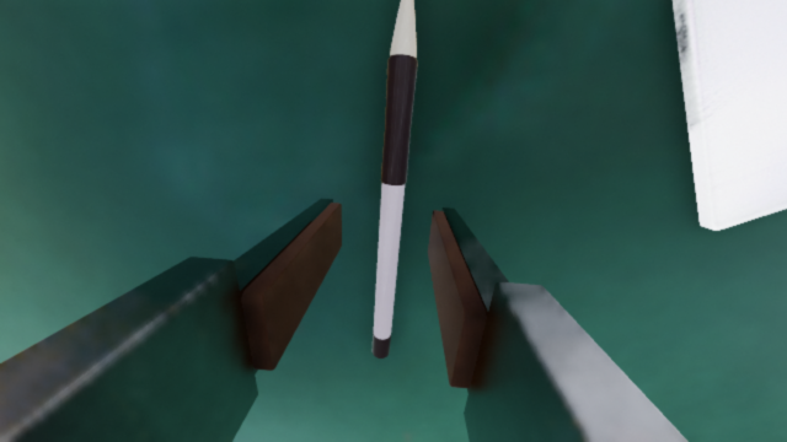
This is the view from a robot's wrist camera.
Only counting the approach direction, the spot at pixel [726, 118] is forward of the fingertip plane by 13 mm.
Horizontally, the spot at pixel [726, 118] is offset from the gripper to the right.
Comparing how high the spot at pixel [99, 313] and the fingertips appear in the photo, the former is lower.
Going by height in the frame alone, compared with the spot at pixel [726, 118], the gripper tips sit lower.
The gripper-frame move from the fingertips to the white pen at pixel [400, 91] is 4 mm to the right, 40 mm up and 9 mm forward.
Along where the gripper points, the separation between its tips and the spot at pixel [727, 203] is 13 mm.
